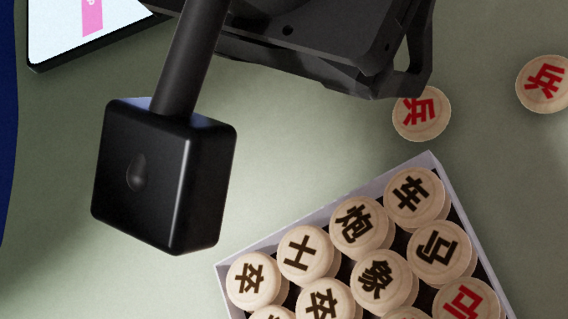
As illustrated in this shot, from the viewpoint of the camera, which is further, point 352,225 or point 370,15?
point 352,225

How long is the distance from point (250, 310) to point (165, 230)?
13.8 centimetres

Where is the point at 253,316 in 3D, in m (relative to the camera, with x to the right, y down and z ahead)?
(-0.013, 0.068, 0.417)

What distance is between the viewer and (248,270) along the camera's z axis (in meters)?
0.427

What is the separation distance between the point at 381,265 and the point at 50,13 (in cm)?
27.7

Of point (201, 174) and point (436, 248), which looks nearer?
point (201, 174)

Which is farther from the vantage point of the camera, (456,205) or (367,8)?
(456,205)

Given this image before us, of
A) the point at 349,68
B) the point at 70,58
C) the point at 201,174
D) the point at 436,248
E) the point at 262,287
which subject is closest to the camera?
the point at 201,174

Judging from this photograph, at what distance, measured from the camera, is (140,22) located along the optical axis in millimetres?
527

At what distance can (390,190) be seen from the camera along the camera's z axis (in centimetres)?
41.0

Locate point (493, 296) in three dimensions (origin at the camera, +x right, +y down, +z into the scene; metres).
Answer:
(0.081, 0.053, 0.375)

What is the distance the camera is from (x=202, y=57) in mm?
298

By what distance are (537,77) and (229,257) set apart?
0.157 m

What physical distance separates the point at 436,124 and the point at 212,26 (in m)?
0.157

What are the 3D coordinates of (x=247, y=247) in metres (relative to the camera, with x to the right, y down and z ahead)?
(-0.017, 0.040, 0.432)

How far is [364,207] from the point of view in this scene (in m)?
0.413

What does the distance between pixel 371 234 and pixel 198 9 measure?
15.0cm

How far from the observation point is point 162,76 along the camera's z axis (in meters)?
0.299

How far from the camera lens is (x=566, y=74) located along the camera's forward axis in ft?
1.326

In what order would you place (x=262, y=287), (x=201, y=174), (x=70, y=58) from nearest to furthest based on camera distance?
1. (x=201, y=174)
2. (x=262, y=287)
3. (x=70, y=58)

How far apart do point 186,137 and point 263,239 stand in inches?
5.95

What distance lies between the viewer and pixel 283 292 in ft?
1.399

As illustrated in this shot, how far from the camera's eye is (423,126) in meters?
0.425
